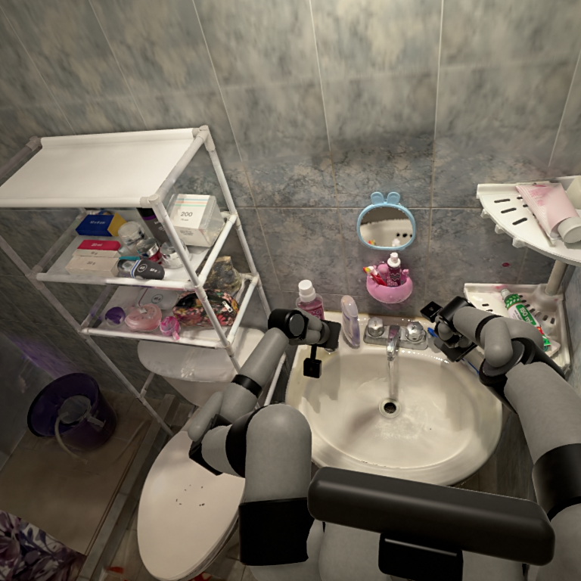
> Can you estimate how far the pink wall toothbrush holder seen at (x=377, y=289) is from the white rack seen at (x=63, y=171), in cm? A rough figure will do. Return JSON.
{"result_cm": 76}
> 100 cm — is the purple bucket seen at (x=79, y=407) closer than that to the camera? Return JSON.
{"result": false}
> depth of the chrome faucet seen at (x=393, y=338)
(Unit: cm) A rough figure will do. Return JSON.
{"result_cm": 109}
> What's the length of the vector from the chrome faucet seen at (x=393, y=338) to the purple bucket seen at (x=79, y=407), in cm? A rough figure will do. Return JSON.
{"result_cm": 156}
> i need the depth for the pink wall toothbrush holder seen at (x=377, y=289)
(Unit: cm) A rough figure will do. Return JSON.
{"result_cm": 108}
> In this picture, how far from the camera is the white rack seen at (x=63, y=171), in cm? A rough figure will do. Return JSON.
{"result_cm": 92}
